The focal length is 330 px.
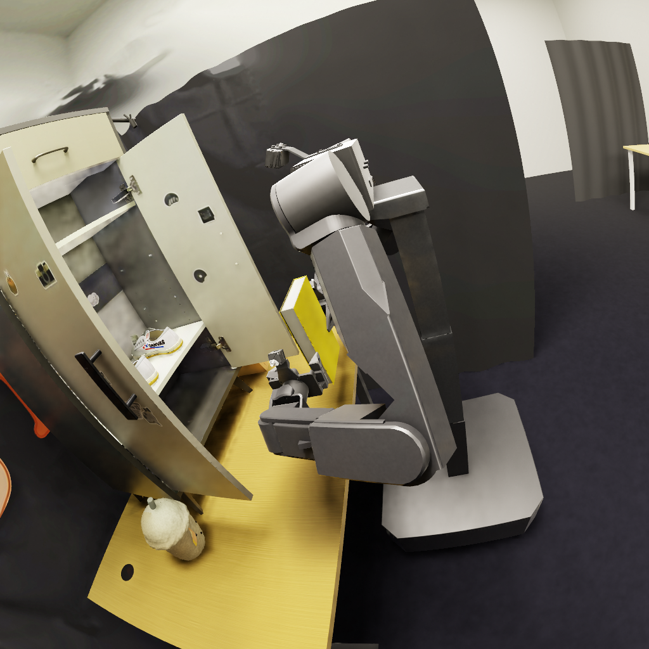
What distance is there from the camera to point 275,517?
2.296 ft

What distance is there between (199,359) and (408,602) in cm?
124.4

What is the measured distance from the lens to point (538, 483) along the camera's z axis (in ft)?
2.975

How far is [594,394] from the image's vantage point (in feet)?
4.145

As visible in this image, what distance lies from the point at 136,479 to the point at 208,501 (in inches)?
9.04

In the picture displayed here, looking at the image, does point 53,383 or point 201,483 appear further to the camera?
point 201,483

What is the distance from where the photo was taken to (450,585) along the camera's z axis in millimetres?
908

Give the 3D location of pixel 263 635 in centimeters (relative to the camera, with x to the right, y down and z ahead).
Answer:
(-12.4, 63.7, 44.6)

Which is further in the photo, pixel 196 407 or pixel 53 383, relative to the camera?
pixel 196 407

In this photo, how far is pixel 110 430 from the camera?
574 millimetres

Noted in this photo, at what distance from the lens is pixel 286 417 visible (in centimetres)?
51.2

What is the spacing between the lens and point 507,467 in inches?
40.05

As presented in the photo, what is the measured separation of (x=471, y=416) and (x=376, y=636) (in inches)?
39.64

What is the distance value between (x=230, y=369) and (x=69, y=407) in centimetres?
61.1

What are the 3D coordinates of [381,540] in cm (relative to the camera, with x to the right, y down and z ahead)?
(24.6, 93.4, 118.9)

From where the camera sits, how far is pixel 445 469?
1129mm

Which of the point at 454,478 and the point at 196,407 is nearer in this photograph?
the point at 196,407
